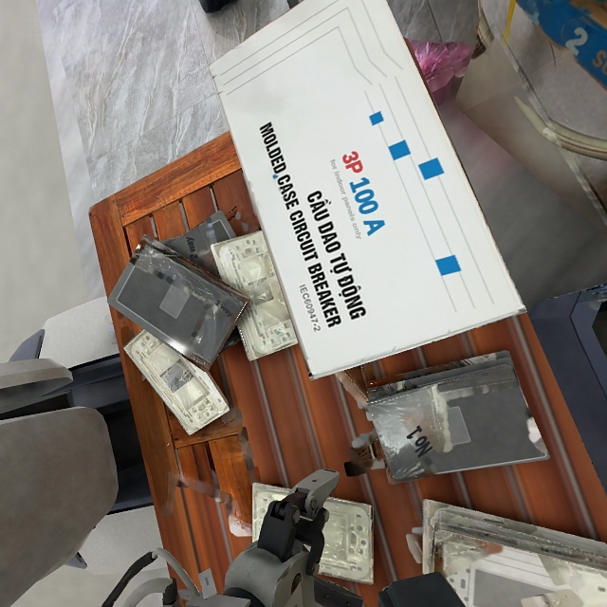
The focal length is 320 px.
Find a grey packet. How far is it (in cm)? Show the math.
Pixel: (450, 415)
Edges: (383, 449), (530, 411)
Size in the image = √((530 − 383)² + (449 − 411)²) = 152 px
Real size ≈ 12.0 cm
Distance = focal length × real size ÷ size in the image = 320 × 12.0 ÷ 152 = 25.3 cm
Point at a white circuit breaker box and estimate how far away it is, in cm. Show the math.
Pixel: (361, 150)
Edges: (254, 208), (451, 144)
Size in the image = √((451 − 254)² + (208 − 144)²) = 207 px
Real size ≈ 15.6 cm
Distance = focal length × real size ÷ size in the image = 320 × 15.6 ÷ 207 = 24.1 cm
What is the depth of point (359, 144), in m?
0.247
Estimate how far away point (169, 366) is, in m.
0.360
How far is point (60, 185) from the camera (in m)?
1.239
